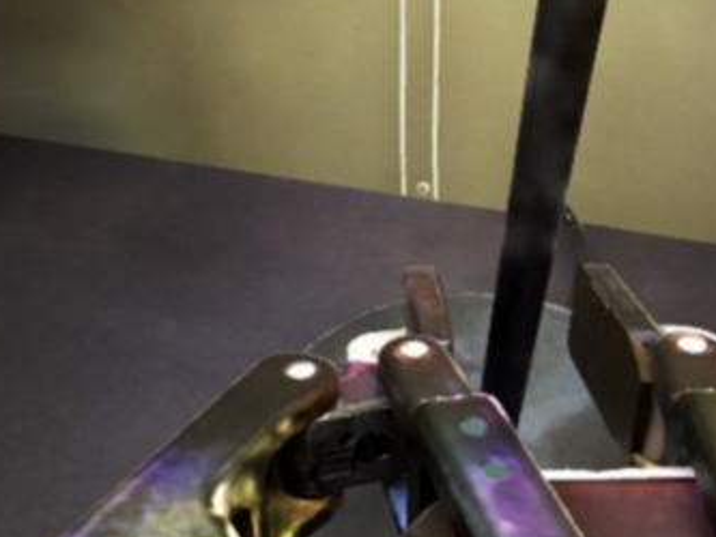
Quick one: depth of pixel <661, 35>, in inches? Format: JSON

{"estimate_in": 14.6}

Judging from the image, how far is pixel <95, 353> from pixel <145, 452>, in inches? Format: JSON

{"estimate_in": 1.9}

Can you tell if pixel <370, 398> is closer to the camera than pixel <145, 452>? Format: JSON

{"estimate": true}

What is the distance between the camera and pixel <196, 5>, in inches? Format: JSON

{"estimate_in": 16.4}

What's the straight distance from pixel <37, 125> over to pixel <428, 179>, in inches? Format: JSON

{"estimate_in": 9.5}

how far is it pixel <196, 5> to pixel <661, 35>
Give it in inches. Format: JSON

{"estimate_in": 9.1}

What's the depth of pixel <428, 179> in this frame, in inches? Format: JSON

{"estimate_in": 17.6}

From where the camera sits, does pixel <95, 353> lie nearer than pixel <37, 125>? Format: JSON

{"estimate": true}

